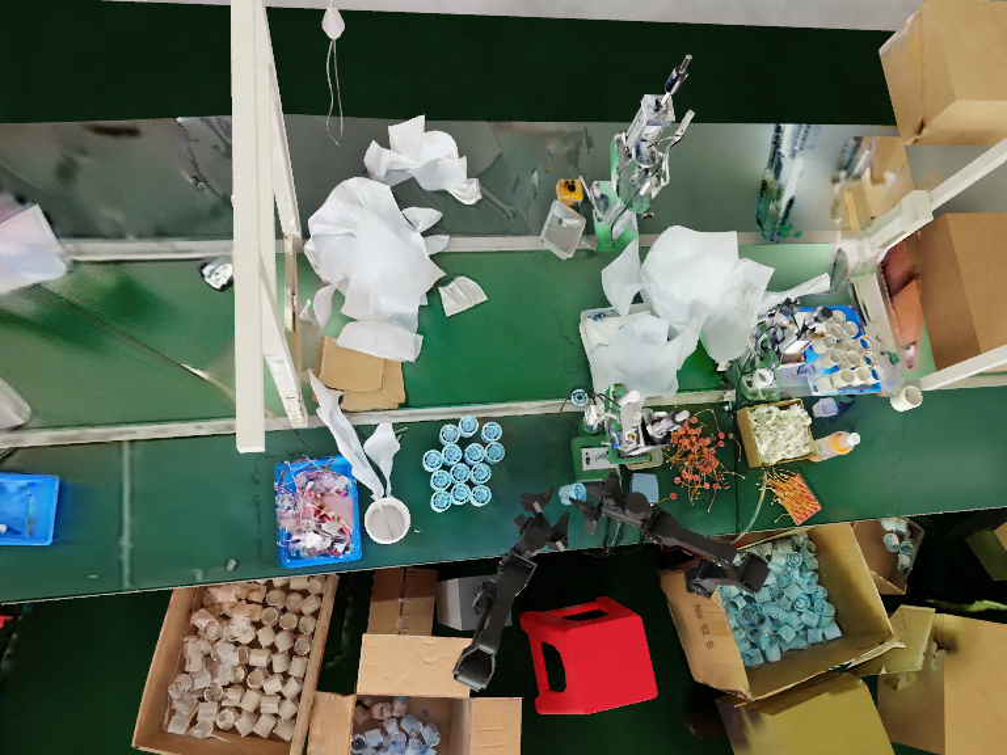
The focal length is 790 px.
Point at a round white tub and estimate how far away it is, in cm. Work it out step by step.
Pixel: (378, 521)
Endpoints: (371, 536), (403, 503)
Apparent size = sqrt((403 - 371)^2 + (536 - 503)^2) = 46 px
True size ≈ 12.1 cm
Distance = focal length * true size / apparent size = 790 * 12.1 / 46 = 207.8 cm
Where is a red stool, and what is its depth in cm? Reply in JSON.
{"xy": [597, 650], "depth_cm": 245.4}
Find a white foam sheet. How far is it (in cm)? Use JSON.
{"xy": [647, 338], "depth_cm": 236.2}
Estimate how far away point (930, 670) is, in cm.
279.5
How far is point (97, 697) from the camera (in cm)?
258.9
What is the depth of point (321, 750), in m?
2.351
